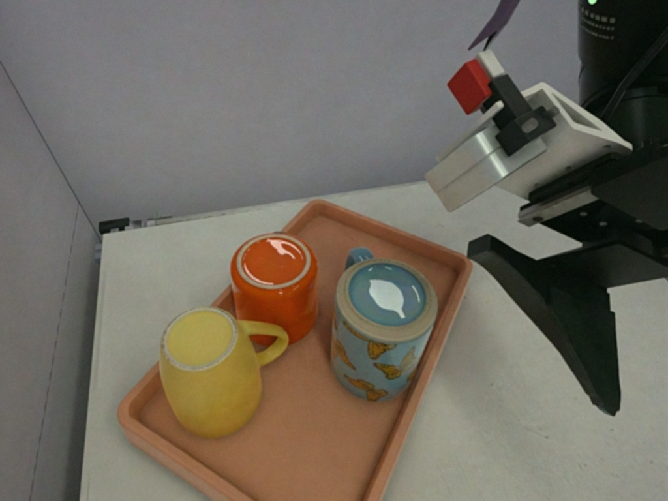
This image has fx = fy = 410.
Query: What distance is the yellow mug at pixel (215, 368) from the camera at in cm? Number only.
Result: 29.6
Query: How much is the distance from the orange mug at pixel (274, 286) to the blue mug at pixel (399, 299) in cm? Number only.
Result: 11.3
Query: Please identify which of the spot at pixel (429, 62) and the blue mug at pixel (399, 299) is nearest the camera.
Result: blue mug at pixel (399, 299)
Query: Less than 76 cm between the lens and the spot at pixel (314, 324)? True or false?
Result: True
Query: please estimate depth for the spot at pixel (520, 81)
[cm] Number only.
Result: 65.5
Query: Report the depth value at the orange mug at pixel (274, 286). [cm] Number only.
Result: 36.7
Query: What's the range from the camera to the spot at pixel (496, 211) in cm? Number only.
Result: 62.2
